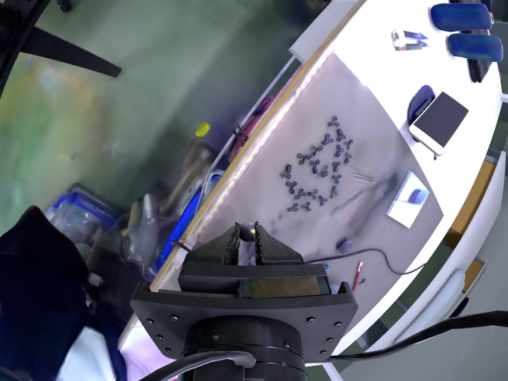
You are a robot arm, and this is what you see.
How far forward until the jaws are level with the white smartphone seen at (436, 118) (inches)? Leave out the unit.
3.8
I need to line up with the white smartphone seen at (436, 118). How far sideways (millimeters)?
right: 254
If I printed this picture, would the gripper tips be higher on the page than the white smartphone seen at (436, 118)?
no
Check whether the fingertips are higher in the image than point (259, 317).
yes
